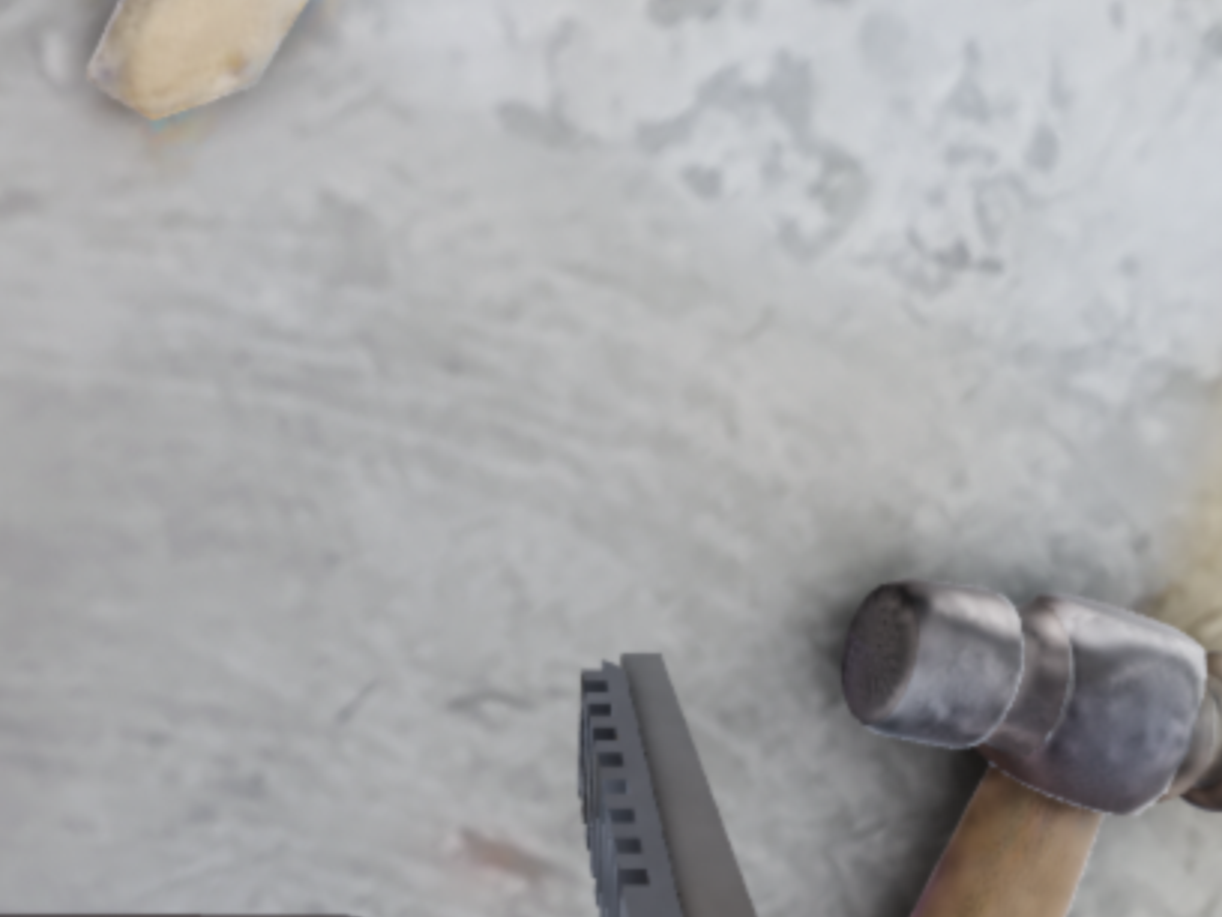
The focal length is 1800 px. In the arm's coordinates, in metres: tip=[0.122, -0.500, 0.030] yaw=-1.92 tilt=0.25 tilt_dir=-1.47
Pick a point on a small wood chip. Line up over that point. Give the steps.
Small wood chip: at (214, 31)
Where the gripper would land: (164, 419)
Error right in the image ≈ 0.008 m
Error up in the image ≈ 0.057 m
Image right, in the arm's axes = (cos(yaw), sin(yaw)) = (cos(-1.92), sin(-1.92)) = (-0.342, -0.940)
Image up, in the arm's axes = (-sin(yaw), cos(yaw)) = (0.940, -0.342)
Move = error right × image right + error up × image up = 0.008 × (-0.342, -0.940) + 0.057 × (0.940, -0.342) = (0.051, -0.027) m
Target = tip + move = (0.122, -0.500) + (0.051, -0.027) = (0.173, -0.527) m
Distance to move = √(0.051² + (-0.027)²) = 0.058 m
Lined up before the move (within 0.02 m)? 0.058 ≥ 0.02, so no
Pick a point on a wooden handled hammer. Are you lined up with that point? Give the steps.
Wooden handled hammer: at (1043, 729)
Where the gripper would land: (164, 419)
Error right in the image ≈ 0.136 m
Error up in the image ≈ -0.053 m
Image right, in the arm's axes = (cos(yaw), sin(yaw)) = (cos(-1.92), sin(-1.92)) = (-0.342, -0.940)
Image up, in the arm's axes = (-sin(yaw), cos(yaw)) = (0.940, -0.342)
Move = error right × image right + error up × image up = 0.136 × (-0.342, -0.940) + (-0.053) × (0.940, -0.342) = (-0.096, -0.110) m
Target = tip + move = (0.122, -0.500) + (-0.096, -0.110) = (0.026, -0.610) m
Distance to move = √((-0.096)² + (-0.110)²) = 0.146 m
Lined up (within 0.02 m)? 0.146 ≥ 0.02, so no
